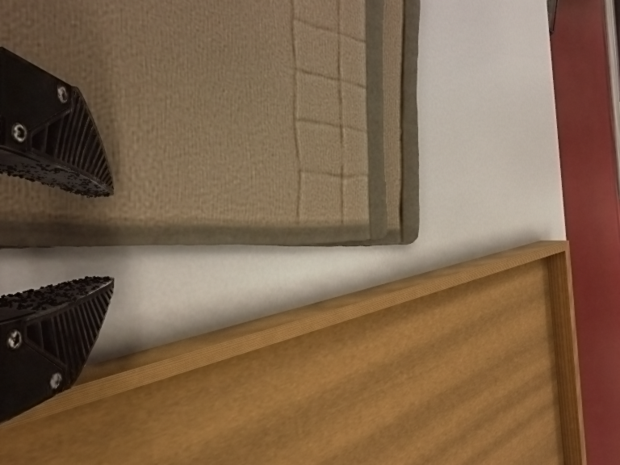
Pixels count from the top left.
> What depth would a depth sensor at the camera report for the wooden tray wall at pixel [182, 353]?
21.1 cm
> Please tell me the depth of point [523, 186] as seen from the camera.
41.9 cm
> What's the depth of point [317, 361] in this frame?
27.3 cm
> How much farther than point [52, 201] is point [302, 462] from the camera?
7.3 cm
